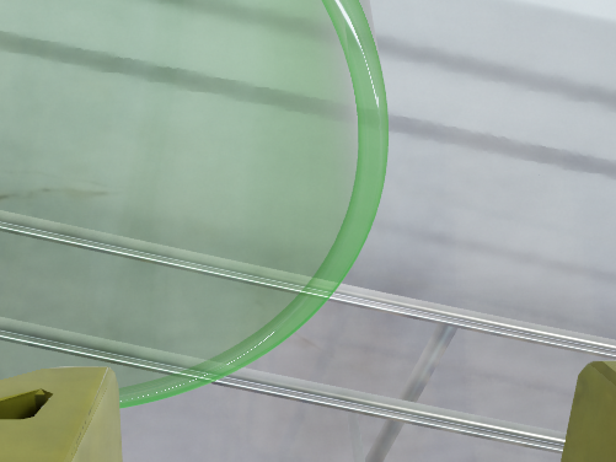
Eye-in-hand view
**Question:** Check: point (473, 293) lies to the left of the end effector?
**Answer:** no

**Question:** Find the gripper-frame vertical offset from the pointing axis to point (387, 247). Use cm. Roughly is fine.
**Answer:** down: 7 cm

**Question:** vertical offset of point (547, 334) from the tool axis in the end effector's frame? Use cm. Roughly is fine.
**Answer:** down: 6 cm

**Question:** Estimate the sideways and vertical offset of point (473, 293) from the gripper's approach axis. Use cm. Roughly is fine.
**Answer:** right: 4 cm and down: 8 cm

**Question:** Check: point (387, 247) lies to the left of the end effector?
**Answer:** no

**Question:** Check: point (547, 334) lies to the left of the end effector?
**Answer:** no

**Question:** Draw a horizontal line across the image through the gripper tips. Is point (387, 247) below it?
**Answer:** no

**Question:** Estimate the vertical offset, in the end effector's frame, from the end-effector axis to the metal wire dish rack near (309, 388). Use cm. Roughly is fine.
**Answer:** down: 6 cm

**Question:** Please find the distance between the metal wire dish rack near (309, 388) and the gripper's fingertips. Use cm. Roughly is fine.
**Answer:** 9 cm

